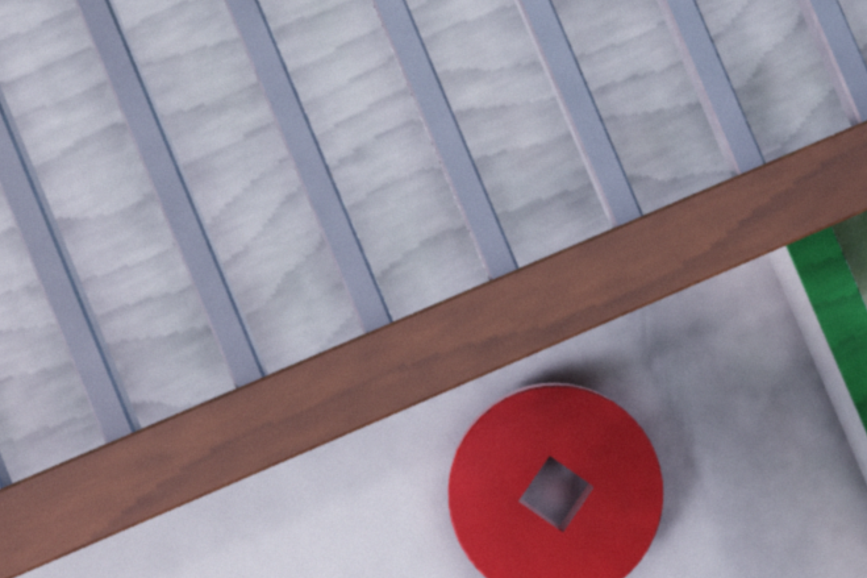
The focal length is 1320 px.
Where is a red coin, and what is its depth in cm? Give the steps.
Position in the image: (525, 539)
Endpoints: (448, 493), (662, 493)
Apparent size = 662 - 448 = 214 px
True size ≈ 3.0 cm
Distance = focal length · true size / apparent size = 1320 · 3.0 / 214 = 18.5 cm
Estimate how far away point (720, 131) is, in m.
0.128
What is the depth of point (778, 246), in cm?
12.6
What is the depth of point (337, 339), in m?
0.156
